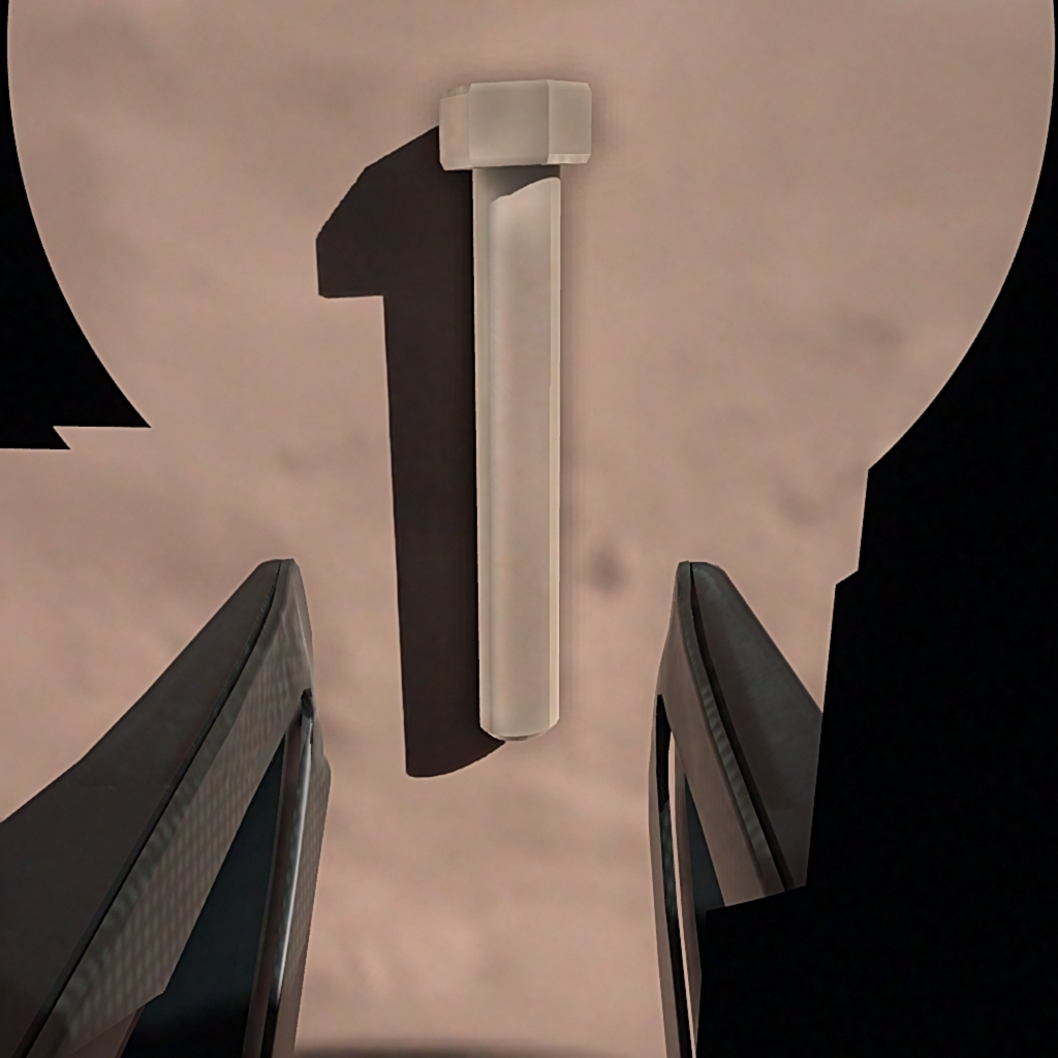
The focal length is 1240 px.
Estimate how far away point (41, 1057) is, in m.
0.059
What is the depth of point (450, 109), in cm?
13.8
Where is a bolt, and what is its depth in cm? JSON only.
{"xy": [508, 228], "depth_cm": 14.1}
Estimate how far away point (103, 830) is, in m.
0.076
